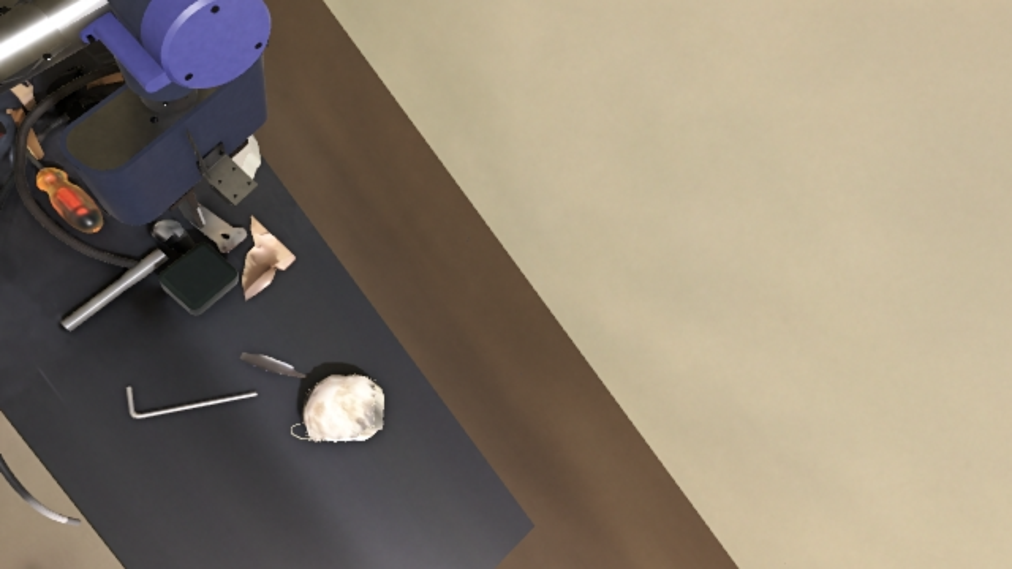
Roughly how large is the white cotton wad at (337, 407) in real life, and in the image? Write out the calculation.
True span: about 7.9 cm
Edge pixels: (303, 407), (384, 407)
Span in pixels = 384 - 303 = 81 px
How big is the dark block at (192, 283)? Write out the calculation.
True span: about 5.8 cm
Edge pixels: (174, 299), (223, 257)
Span in pixels = sqrt((223 - 174)^2 + (299 - 257)^2) = 65 px
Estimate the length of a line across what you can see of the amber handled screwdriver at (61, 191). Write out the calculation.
True span: about 9.0 cm
Edge pixels: (31, 162), (99, 229)
Span in pixels = sqrt((99 - 31)^2 + (229 - 162)^2) = 95 px
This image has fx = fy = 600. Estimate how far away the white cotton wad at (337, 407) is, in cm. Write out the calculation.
Distance = focal length * true span / span in pixels = 600 * 7.9 / 81 = 58.5 cm
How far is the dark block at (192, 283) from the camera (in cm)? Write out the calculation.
Distance = focal length * true span / span in pixels = 600 * 5.8 / 65 = 53.5 cm
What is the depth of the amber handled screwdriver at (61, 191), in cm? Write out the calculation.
Distance = focal length * true span / span in pixels = 600 * 9.0 / 95 = 56.8 cm
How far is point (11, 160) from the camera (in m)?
0.567
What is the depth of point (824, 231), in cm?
31.6
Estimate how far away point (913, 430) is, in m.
0.344
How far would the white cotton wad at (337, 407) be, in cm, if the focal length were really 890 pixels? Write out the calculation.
Distance = focal length * true span / span in pixels = 890 * 7.9 / 81 = 86.8 cm
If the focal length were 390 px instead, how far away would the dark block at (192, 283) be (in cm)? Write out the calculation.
Distance = focal length * true span / span in pixels = 390 * 5.8 / 65 = 34.8 cm
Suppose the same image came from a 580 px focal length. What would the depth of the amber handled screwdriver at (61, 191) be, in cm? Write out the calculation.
Distance = focal length * true span / span in pixels = 580 * 9.0 / 95 = 54.9 cm
